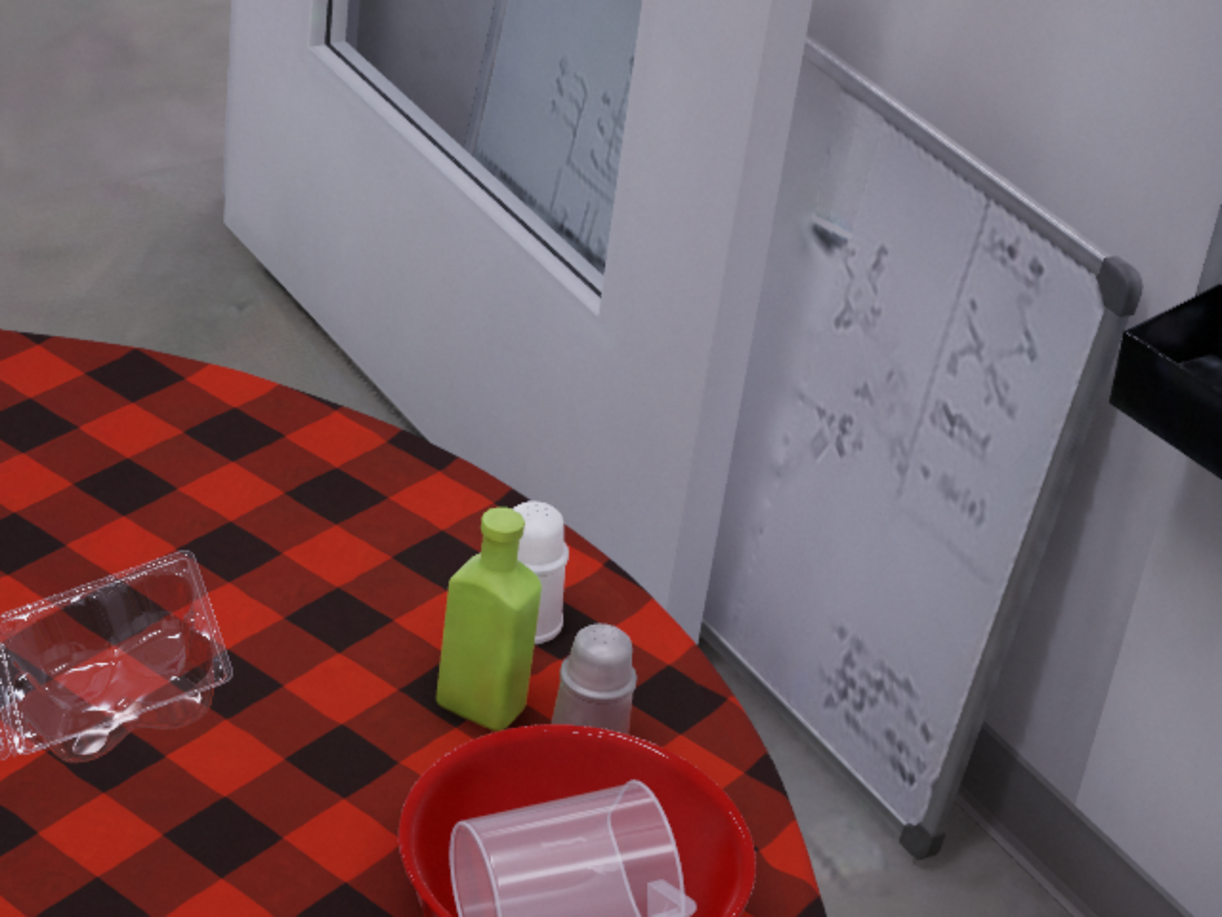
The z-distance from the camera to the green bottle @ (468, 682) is 4 ft.
